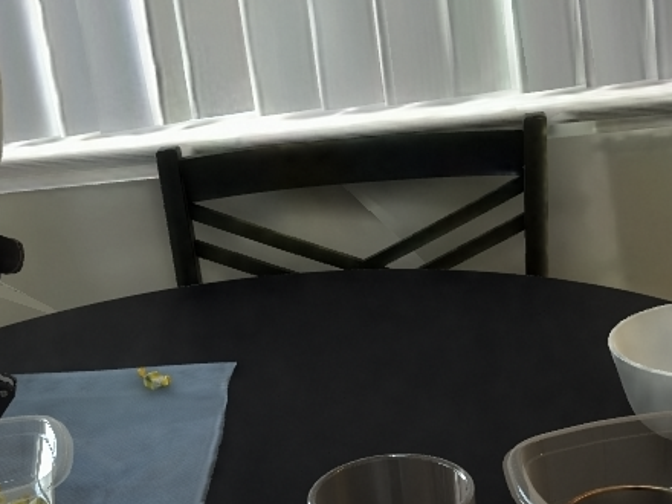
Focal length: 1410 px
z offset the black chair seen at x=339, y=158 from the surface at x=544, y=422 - 0.51 m
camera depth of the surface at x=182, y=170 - 1.65 m
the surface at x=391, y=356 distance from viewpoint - 1.33 m
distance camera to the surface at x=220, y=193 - 1.67 m
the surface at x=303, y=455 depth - 1.15 m
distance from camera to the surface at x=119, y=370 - 1.36 m
